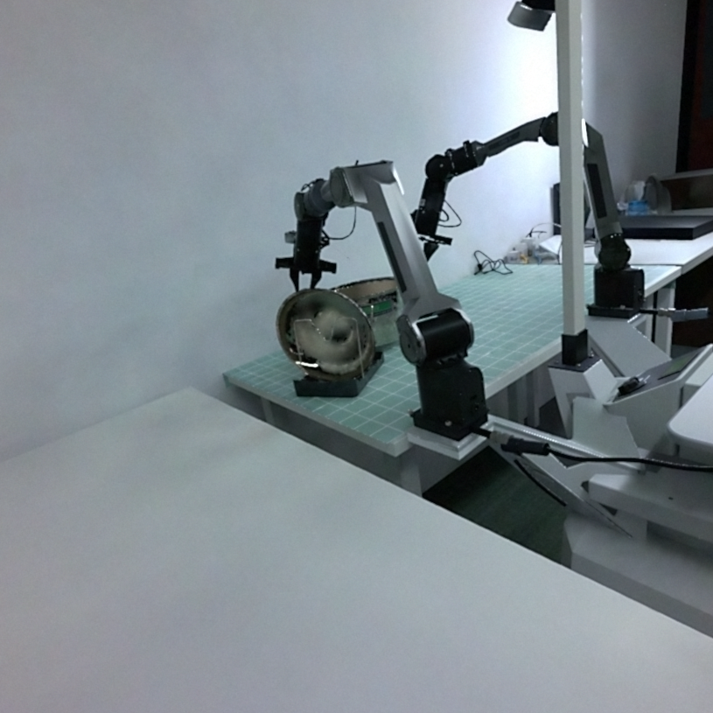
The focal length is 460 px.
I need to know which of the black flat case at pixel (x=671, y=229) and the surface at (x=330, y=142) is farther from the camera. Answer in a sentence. The black flat case at pixel (x=671, y=229) is more distant.
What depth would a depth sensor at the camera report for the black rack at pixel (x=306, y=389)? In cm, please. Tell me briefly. Roughly 92.1 cm.
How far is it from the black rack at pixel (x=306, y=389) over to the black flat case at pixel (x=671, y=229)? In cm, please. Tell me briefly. Close to 160.9 cm.
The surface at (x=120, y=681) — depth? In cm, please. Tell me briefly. 40.6 cm.
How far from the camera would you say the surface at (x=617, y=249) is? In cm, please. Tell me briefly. Roughly 98.7 cm.
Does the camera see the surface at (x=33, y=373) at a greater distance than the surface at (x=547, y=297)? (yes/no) No.
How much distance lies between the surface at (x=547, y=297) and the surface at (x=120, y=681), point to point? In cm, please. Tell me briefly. Approximately 127.7 cm.
